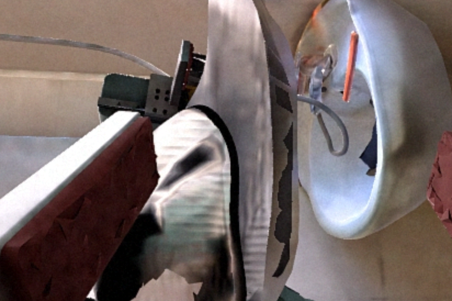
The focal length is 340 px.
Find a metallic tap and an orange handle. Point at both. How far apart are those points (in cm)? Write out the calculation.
Metallic tap: pixel (326, 65), depth ≈ 73.2 cm
Orange handle: pixel (353, 43), depth ≈ 59.4 cm
Gap across the image ≈ 2.7 cm
Depth gap = 73.2 − 59.4 = 13.8 cm
Total distance = √(gap across the image² + depth gap²) = √(2.7² + 13.8²) = 14.1 cm
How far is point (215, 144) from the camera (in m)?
0.22
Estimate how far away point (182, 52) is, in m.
0.24
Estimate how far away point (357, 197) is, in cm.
81.0
